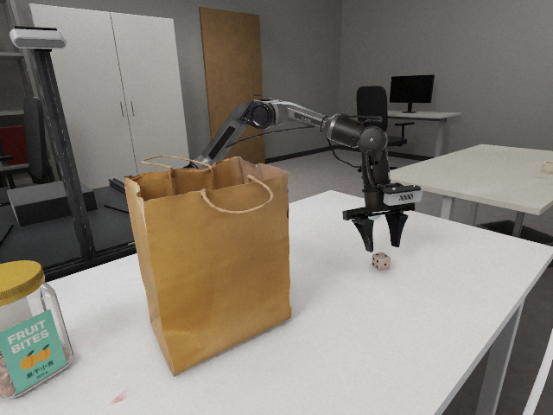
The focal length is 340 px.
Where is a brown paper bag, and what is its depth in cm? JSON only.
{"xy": [219, 263], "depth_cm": 46.3}
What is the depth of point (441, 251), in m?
0.81
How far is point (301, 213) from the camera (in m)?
1.08
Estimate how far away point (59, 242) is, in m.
0.95
